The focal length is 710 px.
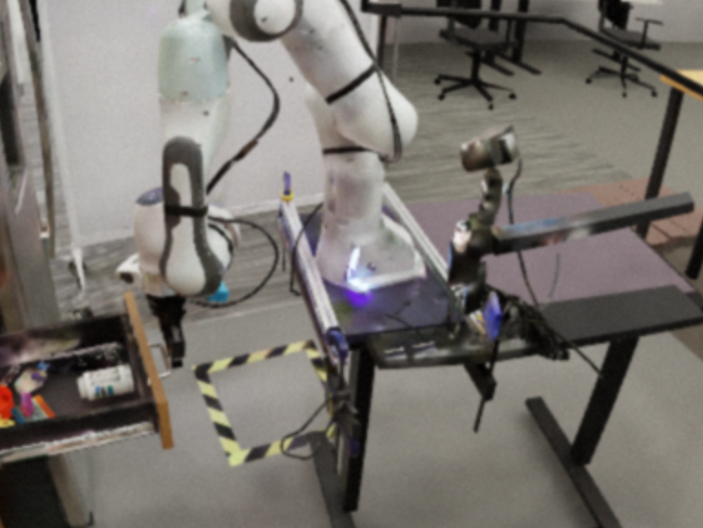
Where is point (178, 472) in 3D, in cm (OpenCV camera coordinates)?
(-51.1, 62.1, 199.0)

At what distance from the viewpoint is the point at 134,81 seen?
2366 millimetres

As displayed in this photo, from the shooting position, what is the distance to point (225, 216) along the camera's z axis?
1136mm

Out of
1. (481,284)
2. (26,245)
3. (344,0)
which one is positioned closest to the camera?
(481,284)

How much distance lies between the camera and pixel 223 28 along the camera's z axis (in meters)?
0.957

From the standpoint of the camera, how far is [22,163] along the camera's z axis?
1444 millimetres

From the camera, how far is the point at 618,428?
225.9 cm

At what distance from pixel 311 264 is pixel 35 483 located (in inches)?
35.02

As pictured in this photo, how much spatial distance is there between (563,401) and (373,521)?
862 mm

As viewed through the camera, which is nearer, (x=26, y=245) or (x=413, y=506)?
(x=26, y=245)

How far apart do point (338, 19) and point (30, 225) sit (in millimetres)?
863

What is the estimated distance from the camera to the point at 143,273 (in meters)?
1.158

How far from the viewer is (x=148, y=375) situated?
1172 mm

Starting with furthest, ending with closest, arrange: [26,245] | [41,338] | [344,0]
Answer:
1. [26,245]
2. [41,338]
3. [344,0]

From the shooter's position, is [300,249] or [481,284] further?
[300,249]

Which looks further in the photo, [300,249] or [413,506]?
[413,506]

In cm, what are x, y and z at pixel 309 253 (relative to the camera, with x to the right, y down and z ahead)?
(-8.3, -2.2, 140.0)

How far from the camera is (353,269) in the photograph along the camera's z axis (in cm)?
133.5

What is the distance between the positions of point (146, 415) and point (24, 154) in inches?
28.12

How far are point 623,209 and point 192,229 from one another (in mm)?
610

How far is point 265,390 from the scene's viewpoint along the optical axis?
91.67 inches

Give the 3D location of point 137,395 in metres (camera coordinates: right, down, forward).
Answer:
(-0.397, 0.246, 1.258)

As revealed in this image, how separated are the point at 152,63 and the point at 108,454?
4.413 ft
